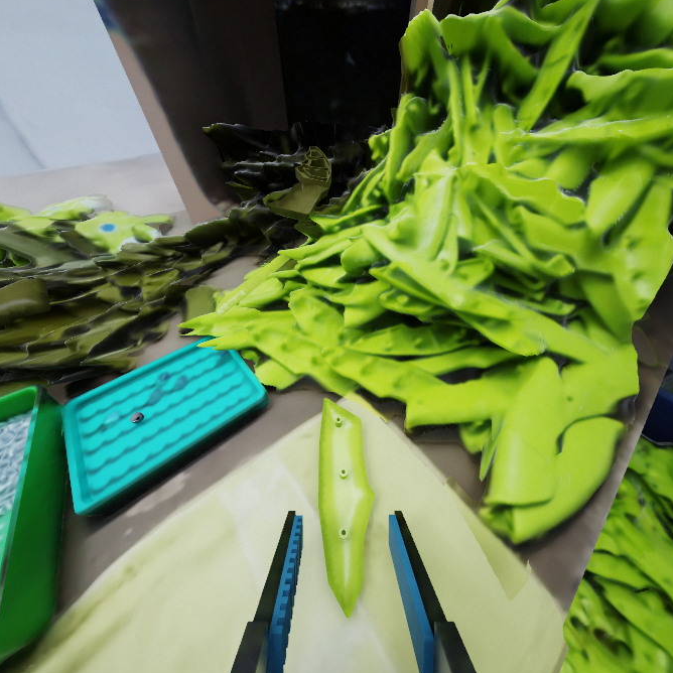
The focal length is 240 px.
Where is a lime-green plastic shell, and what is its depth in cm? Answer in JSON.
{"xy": [345, 580], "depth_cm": 13.2}
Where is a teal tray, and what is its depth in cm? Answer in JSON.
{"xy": [111, 466], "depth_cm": 16.7}
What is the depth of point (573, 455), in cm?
16.6
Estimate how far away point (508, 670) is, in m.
0.115
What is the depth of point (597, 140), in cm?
20.3
